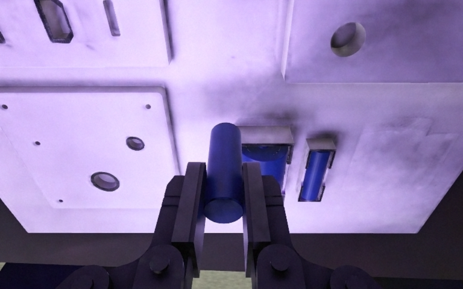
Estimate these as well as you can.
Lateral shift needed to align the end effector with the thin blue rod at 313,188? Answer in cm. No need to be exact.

7 to the right

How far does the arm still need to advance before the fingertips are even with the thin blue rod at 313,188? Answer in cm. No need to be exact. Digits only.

7

